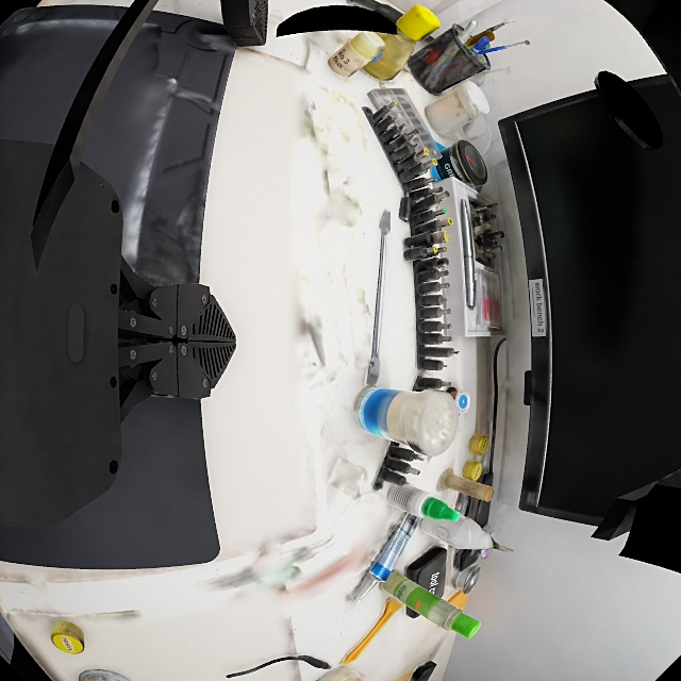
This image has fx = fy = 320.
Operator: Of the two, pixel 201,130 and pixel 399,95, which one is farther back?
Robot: Pixel 399,95 is the more distant one.
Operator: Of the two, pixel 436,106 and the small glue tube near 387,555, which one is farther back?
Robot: Pixel 436,106 is the more distant one.
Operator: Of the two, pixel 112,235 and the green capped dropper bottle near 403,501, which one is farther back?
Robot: The green capped dropper bottle near 403,501 is the more distant one.
